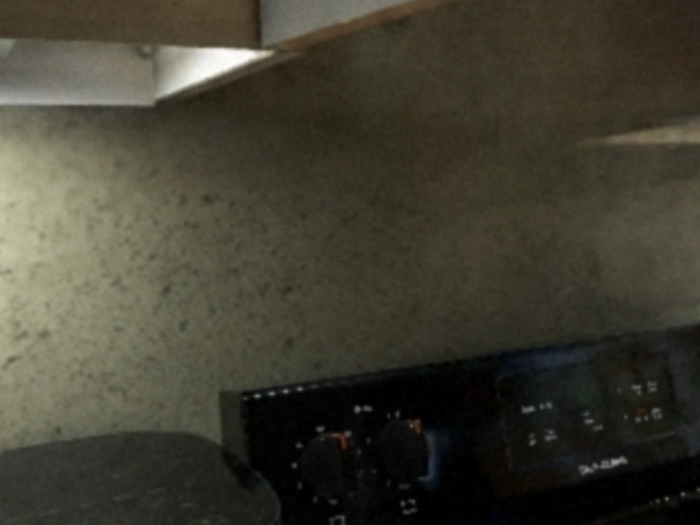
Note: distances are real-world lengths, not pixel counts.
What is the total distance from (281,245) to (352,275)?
3.33 inches

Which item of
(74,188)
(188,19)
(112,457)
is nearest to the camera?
(188,19)

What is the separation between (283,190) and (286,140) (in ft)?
0.15

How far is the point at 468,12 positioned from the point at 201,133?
0.32 metres

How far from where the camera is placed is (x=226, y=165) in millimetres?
761

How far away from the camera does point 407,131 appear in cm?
84.9

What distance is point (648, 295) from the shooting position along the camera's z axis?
1033mm

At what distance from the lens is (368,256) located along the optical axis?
0.84 metres

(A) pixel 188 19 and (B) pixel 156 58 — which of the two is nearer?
(A) pixel 188 19

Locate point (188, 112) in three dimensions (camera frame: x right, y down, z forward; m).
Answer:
(-0.145, -0.131, 0.741)

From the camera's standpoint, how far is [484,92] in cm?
89.1

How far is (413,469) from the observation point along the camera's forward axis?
685 mm

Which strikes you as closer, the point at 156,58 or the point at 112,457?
the point at 112,457

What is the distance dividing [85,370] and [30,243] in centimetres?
12.0

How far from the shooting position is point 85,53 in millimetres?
695

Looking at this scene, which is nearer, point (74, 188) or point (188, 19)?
point (188, 19)

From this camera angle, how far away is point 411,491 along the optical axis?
71.3 cm

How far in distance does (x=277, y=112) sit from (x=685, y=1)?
55.4cm

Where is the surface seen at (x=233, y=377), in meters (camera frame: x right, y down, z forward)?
(-0.114, 0.113, 0.776)

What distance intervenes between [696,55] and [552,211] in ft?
0.94

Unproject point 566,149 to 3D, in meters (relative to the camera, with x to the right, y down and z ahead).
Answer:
(0.248, -0.126, 0.951)

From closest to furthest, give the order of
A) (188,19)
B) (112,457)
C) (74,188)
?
(188,19)
(112,457)
(74,188)

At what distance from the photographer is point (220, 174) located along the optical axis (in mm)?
758
